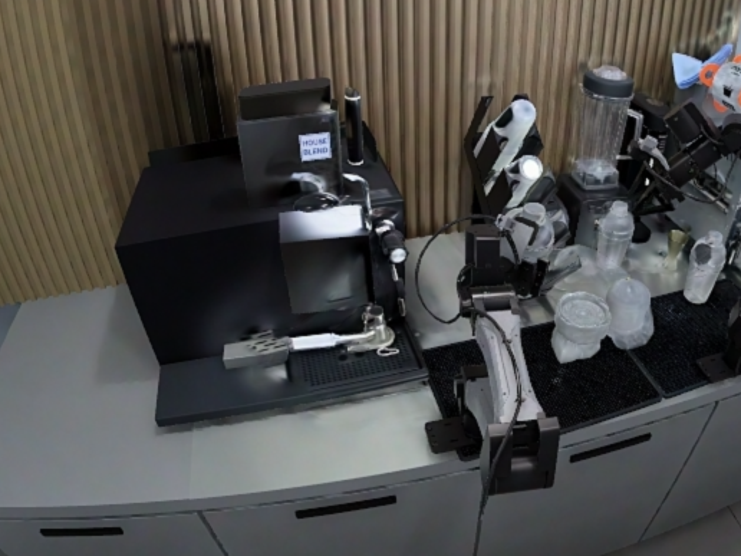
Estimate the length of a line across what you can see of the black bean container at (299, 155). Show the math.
Actual size ≈ 18.2 cm
Edges: (242, 161), (340, 147)
Apparent size = √((340 − 242)² + (161 − 147)²) = 99 px
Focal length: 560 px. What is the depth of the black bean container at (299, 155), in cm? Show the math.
Depth = focal length × actual size ÷ apparent size = 560 × 18.2 ÷ 99 = 102.9 cm
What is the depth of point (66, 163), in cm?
115.9
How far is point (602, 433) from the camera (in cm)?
106.3
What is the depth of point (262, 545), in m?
1.034
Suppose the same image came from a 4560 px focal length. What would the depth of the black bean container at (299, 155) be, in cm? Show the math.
Depth = focal length × actual size ÷ apparent size = 4560 × 18.2 ÷ 99 = 838.3 cm
